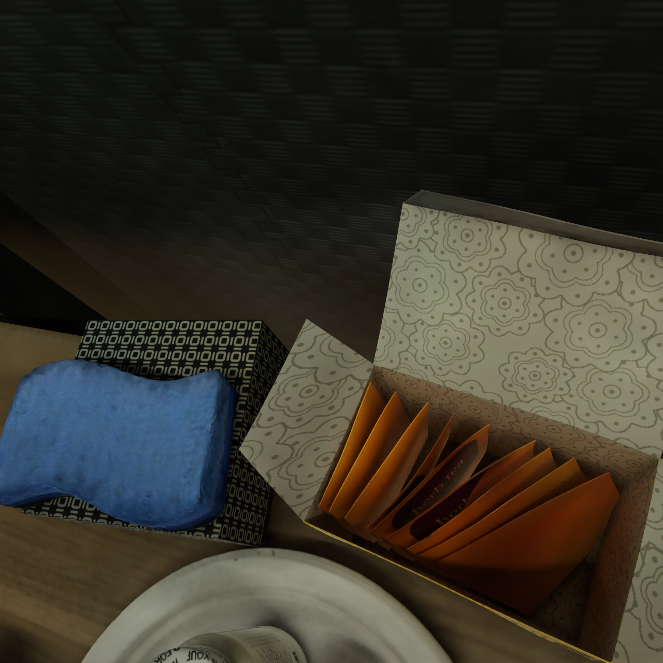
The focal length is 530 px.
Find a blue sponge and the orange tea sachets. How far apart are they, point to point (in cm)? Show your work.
Blue sponge: pixel (117, 459), depth ~ 23.7 cm
Orange tea sachets: pixel (517, 560), depth ~ 21.6 cm
Difference in the image plane ~ 17.4 cm
Depth difference = 23.7 - 21.6 = 2.1 cm
Straight-line distance = sqrt(difference in the image plane**2 + depth difference**2) = sqrt(17.4**2 + 2.1**2) = 17.5 cm
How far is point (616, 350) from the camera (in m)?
0.183
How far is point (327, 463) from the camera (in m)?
0.212
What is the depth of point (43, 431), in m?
0.249
